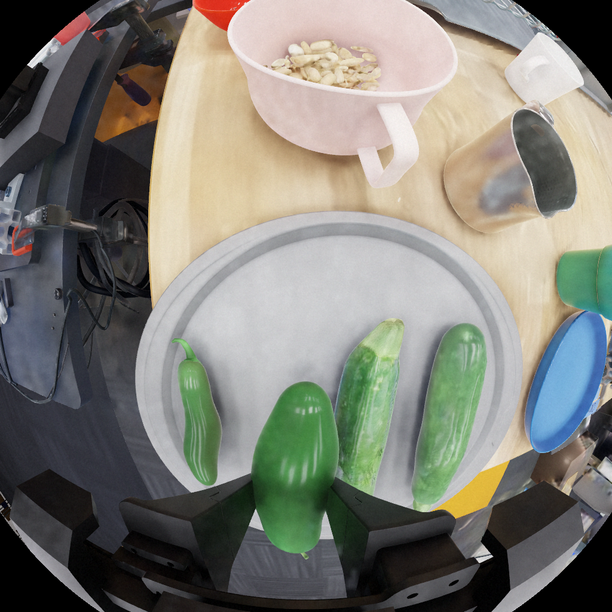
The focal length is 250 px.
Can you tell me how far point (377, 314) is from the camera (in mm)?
177

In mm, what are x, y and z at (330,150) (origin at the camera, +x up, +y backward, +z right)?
(98, -140, 15)

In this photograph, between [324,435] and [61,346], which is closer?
[324,435]

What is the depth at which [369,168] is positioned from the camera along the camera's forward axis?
0.136 meters

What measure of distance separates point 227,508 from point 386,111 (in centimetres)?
17.5

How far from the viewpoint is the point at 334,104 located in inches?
3.54

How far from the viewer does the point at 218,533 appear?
60 millimetres

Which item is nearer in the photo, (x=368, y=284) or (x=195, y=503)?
(x=195, y=503)

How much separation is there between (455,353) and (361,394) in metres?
0.071

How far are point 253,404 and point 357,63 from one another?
11.12 inches

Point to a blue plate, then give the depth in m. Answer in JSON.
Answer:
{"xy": [584, 347], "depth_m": 0.182}

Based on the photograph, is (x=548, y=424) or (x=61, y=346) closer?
(x=61, y=346)

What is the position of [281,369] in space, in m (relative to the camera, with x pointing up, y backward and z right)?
(-0.046, -0.183, -0.018)

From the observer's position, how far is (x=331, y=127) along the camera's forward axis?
11.3 centimetres

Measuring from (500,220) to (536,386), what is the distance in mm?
176

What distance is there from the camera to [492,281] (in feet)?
0.538

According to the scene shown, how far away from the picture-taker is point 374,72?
0.449 ft

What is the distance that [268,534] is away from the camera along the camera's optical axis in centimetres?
10.2

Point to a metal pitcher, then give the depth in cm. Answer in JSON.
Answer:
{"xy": [496, 171], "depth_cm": 10.5}
